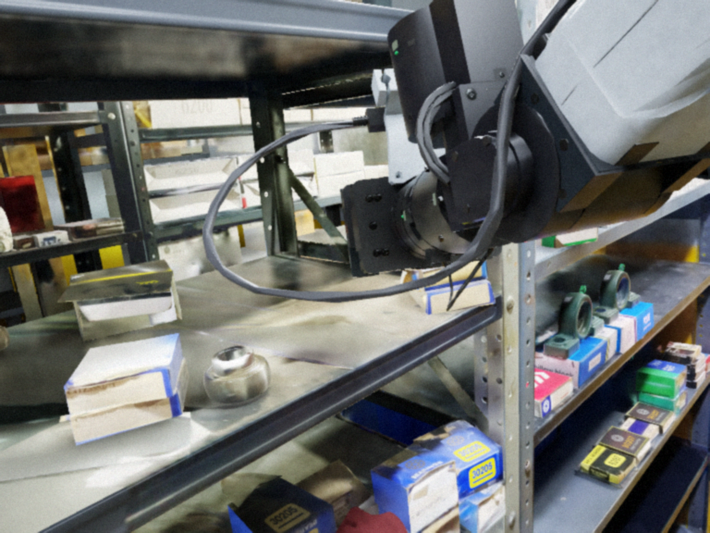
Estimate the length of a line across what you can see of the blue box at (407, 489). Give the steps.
Physical span: about 9.4 cm
Edges: (381, 507), (453, 459)
Apparent span = sqrt((453 - 381)^2 + (507 - 459)^2) = 87 px
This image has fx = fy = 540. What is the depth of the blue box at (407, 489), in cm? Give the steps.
Distance = focal length * physical span / apparent span = 540 * 9.4 / 87 = 58.3 cm
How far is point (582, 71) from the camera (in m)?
0.18
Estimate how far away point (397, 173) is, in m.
0.37
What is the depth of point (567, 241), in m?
0.66
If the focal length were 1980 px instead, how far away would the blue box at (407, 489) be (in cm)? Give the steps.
Distance = focal length * physical span / apparent span = 1980 * 9.4 / 87 = 213.9 cm
